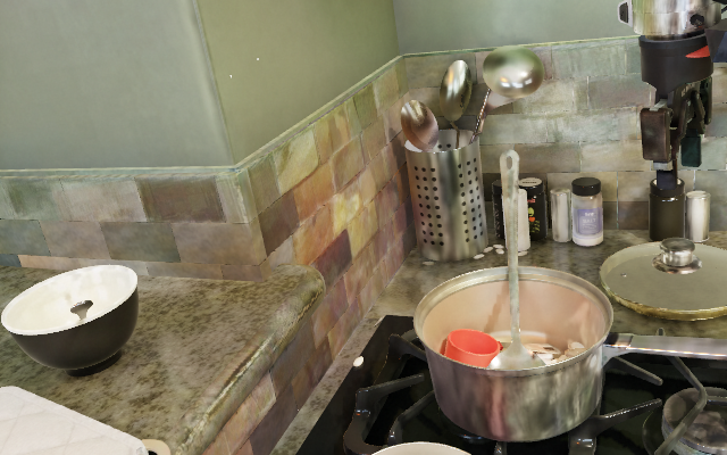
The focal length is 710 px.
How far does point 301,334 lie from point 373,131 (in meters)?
0.334

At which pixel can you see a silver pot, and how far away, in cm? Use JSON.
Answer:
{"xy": [510, 410], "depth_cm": 60.1}

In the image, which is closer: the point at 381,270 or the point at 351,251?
the point at 351,251

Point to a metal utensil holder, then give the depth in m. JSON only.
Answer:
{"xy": [449, 190], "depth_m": 1.046}

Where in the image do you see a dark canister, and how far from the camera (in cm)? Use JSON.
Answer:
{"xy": [666, 220], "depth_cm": 102.1}

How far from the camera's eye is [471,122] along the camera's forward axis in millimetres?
1121

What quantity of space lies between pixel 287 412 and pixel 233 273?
17.0cm

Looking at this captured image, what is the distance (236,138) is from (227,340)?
0.667 ft

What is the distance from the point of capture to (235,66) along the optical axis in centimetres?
70.2

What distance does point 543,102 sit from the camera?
106.7 centimetres

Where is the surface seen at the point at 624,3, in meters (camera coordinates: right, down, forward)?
(0.298, -0.255, 0.809)

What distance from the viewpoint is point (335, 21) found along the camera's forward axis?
910 mm

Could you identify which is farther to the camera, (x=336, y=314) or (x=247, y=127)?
(x=336, y=314)

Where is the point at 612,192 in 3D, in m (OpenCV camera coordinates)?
(0.383, -0.053, 1.086)

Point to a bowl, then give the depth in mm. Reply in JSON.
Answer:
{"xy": [44, 324], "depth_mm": 645}

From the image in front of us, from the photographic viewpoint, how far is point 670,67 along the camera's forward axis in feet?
2.468

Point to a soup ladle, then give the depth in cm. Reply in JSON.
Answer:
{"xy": [514, 75], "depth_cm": 97.6}

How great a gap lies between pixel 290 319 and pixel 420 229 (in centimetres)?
46.7

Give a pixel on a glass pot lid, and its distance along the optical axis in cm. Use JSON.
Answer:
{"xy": [640, 274], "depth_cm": 91.4}

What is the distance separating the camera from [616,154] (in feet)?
3.477

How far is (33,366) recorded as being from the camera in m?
0.645

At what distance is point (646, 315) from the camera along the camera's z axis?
87.8cm
